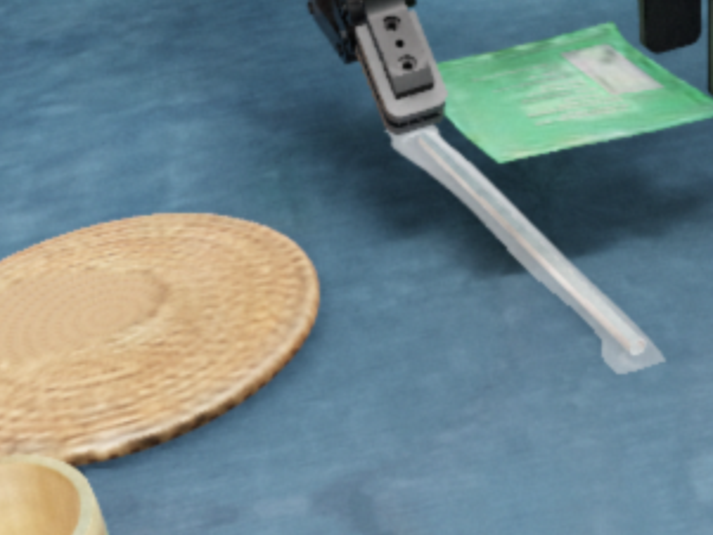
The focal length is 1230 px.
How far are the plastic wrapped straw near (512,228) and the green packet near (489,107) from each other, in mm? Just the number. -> 52
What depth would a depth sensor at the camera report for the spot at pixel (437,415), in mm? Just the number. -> 383
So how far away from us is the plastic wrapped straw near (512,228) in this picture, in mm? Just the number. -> 462
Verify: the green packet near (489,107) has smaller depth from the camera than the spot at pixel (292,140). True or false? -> true
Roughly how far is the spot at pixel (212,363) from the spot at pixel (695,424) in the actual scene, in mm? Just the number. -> 159
